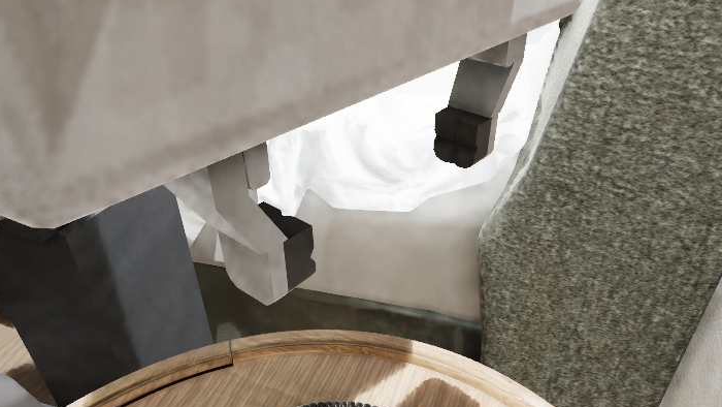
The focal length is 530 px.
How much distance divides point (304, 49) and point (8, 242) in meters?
0.557

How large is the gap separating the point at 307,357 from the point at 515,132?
1.210ft

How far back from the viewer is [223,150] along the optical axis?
0.091 meters

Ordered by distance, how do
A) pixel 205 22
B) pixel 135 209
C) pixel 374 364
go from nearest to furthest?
1. pixel 205 22
2. pixel 374 364
3. pixel 135 209

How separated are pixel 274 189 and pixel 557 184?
0.333m

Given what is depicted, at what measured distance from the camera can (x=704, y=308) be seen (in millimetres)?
533

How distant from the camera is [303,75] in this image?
0.322ft

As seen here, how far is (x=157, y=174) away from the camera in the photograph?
0.084 m

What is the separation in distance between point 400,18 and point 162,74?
55 mm

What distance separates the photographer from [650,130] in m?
0.466

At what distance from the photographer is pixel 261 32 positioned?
88 millimetres

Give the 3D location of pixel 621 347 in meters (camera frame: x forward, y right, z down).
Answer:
(0.595, 0.311, 0.172)

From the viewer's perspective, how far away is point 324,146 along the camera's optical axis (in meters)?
0.663

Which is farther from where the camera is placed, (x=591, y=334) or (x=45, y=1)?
(x=591, y=334)

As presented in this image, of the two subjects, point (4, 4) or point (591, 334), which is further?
point (591, 334)

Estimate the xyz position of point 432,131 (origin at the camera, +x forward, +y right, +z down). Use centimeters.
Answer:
(63.8, 9.0, -8.5)

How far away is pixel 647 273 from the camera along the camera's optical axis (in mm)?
536

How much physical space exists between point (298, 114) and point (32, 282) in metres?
0.572

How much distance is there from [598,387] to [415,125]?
40.5 cm

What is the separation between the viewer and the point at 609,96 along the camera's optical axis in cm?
46.7

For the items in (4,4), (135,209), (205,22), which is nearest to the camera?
(4,4)

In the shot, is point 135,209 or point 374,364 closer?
point 374,364

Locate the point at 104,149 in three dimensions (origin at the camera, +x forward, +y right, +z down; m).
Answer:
(0.075, -0.034, -0.007)
